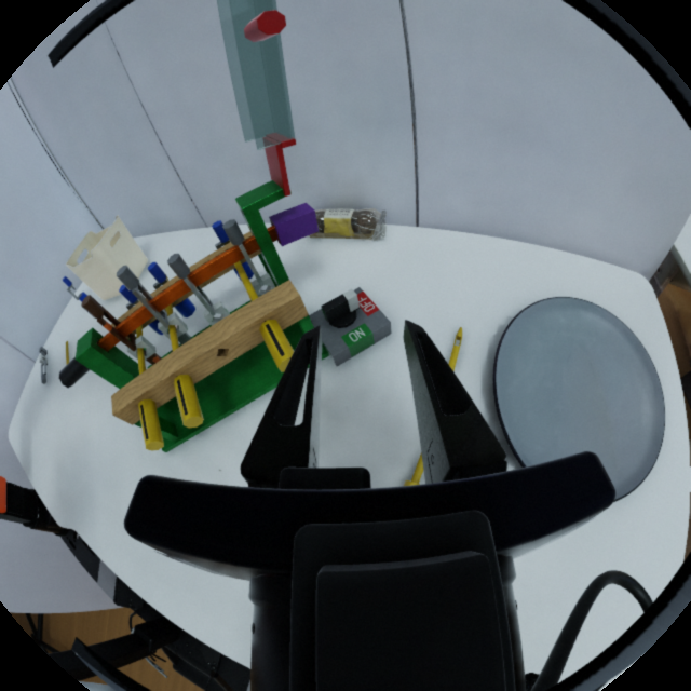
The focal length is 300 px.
How much distance separates the camera from the wrapped snack packet at pixel <365, 226>? Use a full sentence. The camera's distance to the wrapped snack packet at pixel <365, 226> comes out to 379 mm.
Taking the grey lever at pixel <129, 282> as the closer one, how much farther is point <138, 274>? Use a full sentence. With the grey lever at pixel <129, 282> set to zero depth, point <138, 274> sits at 270 mm.
Which is farther from the spot the photo was taken from, point <473, 447> or the grey plate at pixel <609, 376>? Use a full sentence. Of point <473, 447> and the grey plate at pixel <609, 376>, the one farther from the camera is the grey plate at pixel <609, 376>.
What's the distance to the purple block at pixel <294, 230> from the camera position? Use a full sentence. The distance from the camera to the purple block at pixel <294, 230> is 249 mm.
Length of the straight line joining the grey plate at pixel <609, 376> and the grey lever at pixel <129, 282>? Use a full sentence. The distance from the grey plate at pixel <609, 376> to the grey lever at pixel <129, 282> is 476 mm.
Who's closer to the camera, point <94, 229> or the cream box at pixel <98, 245>? Use a full sentence. Comparing how far point <94, 229> and the cream box at pixel <98, 245> are from the camera, the nearer is the cream box at pixel <98, 245>.
Say how far the purple block at pixel <294, 230> is from the wrapped snack packet at pixel <365, 226>. Use a full sentence. The real-world distance between the purple block at pixel <294, 230> and the wrapped snack packet at pixel <365, 226> is approximately 161 mm.
